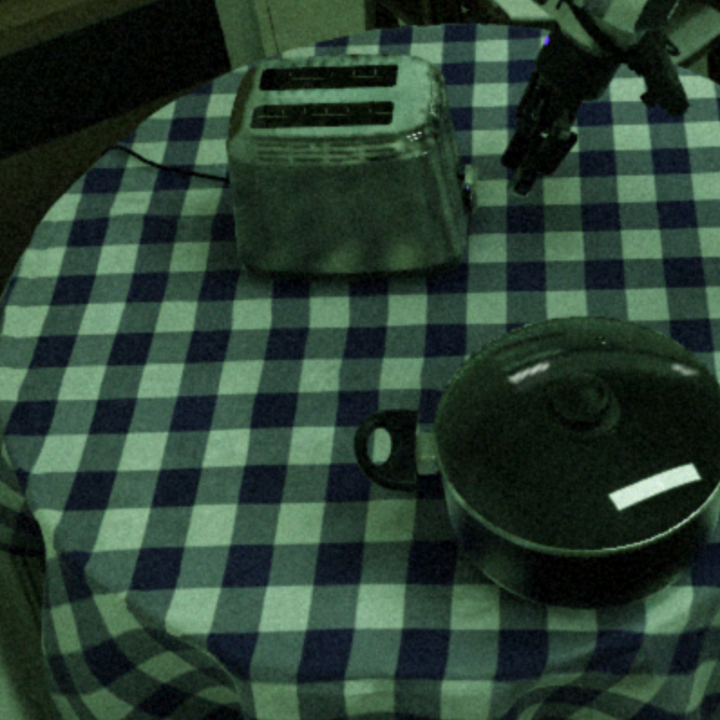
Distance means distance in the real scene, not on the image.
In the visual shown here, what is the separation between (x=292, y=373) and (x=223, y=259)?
18.7cm

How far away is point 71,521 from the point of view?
4.105ft

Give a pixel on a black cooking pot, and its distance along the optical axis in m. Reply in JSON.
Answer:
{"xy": [521, 563], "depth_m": 1.070}

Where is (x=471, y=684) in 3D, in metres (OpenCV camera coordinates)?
(0.091, 0.265, 1.103)

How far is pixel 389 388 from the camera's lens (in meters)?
1.31

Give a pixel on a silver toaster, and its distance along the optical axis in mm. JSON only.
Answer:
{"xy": [395, 181], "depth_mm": 1294}

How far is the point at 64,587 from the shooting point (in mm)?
1247

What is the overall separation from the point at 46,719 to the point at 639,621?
739 millimetres

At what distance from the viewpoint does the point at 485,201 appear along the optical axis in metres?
1.47

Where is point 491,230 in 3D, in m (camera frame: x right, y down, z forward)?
(0.140, -0.138, 1.435)

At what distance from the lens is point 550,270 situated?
54.59 inches

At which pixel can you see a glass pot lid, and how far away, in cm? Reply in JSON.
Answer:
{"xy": [603, 424], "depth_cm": 107.6}

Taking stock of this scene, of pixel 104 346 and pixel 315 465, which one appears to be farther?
pixel 104 346

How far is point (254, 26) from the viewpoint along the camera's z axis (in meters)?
2.46

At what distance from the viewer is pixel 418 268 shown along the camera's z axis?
138.0 centimetres

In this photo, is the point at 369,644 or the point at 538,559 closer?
the point at 538,559

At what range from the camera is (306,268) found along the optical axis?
138.8 centimetres

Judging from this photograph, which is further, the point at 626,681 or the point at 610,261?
the point at 610,261

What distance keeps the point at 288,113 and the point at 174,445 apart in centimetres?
34.2

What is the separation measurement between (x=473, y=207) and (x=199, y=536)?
0.44 m
